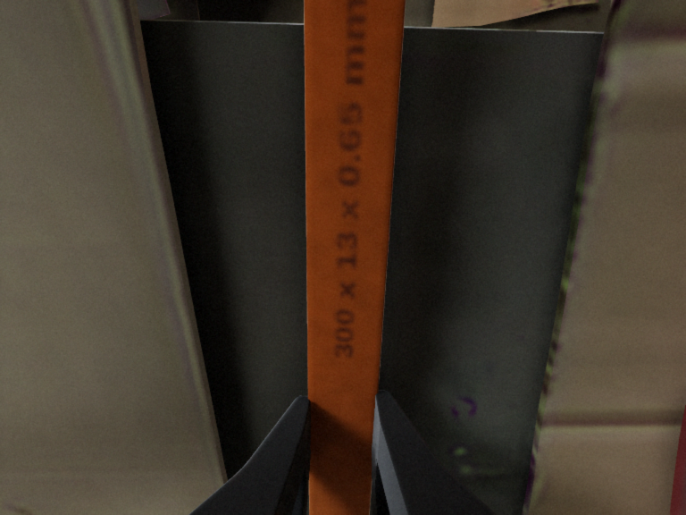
Quick one: depth of the orange hacksaw blade seen at [351, 228] in centimetres? Round it. Write numbers in words.
Answer:
Nine centimetres.
Pixel [559, 371] closer than 5 centimetres to the lens?
Answer:
No.
For this image, is pixel [317, 341] less than 20 centimetres away from the camera?
Answer:
Yes.
What distance separates pixel [25, 135] from the camera in centimetres? Round it. Write numbers in words.
Answer:
Nine centimetres.
What's the distance to pixel [154, 375] from the camera position in centimetres? Round it. Write numbers in words.
Answer:
Eleven centimetres.
Let me know whether pixel [73, 74] is farther from the camera than 5.5 centimetres.
Answer:
Yes.
Let me know the depth of pixel [21, 139]. (in centimetres) Round it. Write numbers in words.
Answer:
Nine centimetres.
